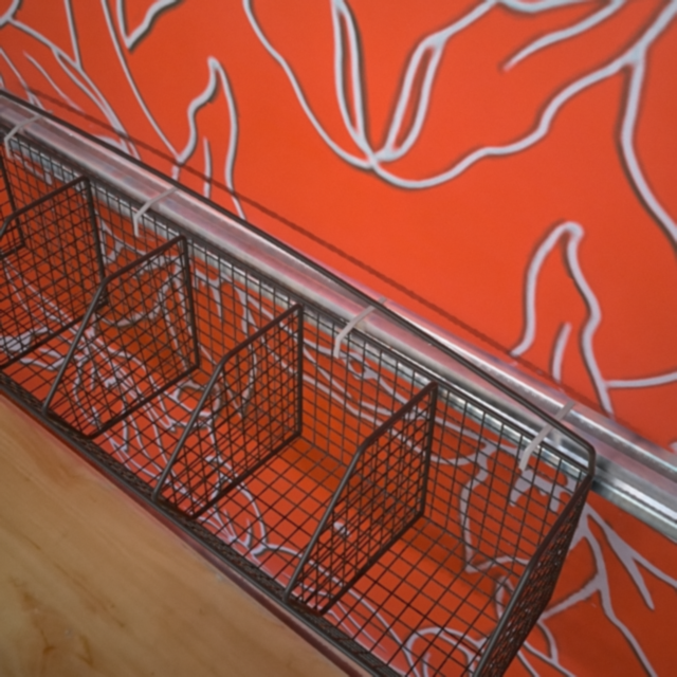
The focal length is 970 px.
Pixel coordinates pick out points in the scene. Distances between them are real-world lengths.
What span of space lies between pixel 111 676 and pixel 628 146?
2.104 ft

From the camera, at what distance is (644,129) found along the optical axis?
1.485 ft

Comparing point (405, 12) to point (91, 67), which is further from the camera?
point (91, 67)

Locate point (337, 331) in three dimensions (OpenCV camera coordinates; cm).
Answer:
(0.0, -0.4, 63.4)

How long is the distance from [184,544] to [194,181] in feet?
1.35

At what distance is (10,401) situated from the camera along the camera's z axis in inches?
43.59

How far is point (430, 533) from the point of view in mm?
741

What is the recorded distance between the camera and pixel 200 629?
888 mm

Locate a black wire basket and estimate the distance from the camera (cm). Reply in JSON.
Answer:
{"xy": [359, 657], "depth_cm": 52.2}

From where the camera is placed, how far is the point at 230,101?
631mm

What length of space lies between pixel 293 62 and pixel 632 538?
355mm

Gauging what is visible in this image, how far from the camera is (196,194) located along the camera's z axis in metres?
0.64

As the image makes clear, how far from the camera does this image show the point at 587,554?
634 millimetres

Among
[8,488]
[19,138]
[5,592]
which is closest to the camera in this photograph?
[19,138]

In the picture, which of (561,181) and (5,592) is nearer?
(561,181)

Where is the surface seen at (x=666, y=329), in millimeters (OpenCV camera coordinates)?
(170, -5, 501)

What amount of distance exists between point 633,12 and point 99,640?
70.0cm

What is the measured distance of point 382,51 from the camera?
529 millimetres
